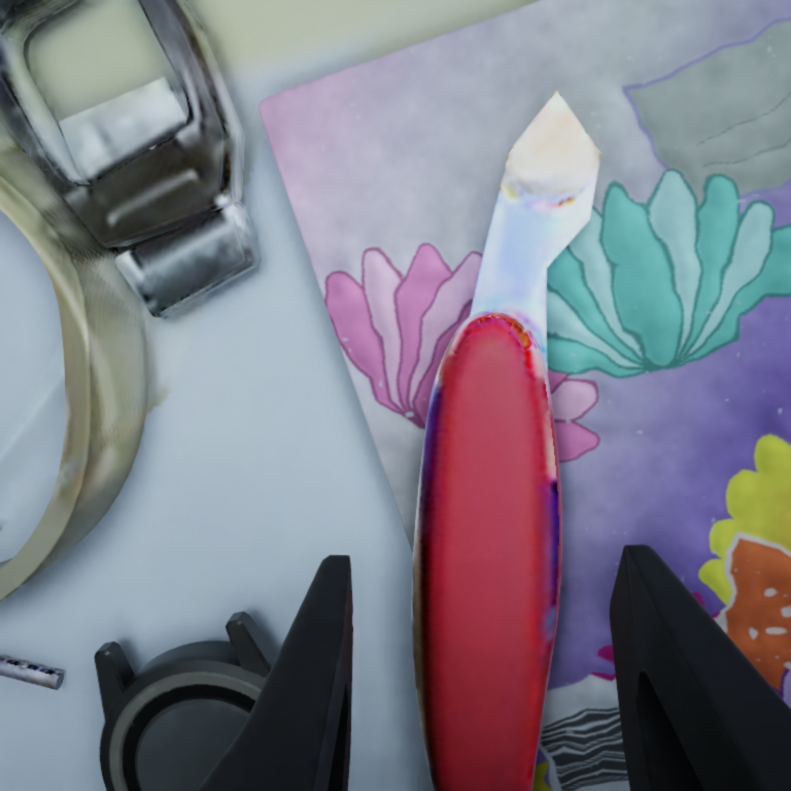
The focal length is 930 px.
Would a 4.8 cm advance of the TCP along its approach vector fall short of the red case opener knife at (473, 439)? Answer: No
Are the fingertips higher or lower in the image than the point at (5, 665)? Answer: Higher
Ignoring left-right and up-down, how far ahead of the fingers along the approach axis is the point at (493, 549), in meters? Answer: 0.011 m
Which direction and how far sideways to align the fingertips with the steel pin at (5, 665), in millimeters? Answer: 82 mm to the left
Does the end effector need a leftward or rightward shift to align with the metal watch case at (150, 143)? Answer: Left
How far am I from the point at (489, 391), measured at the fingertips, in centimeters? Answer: 2.6 cm
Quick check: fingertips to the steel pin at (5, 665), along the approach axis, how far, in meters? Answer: 0.019 m
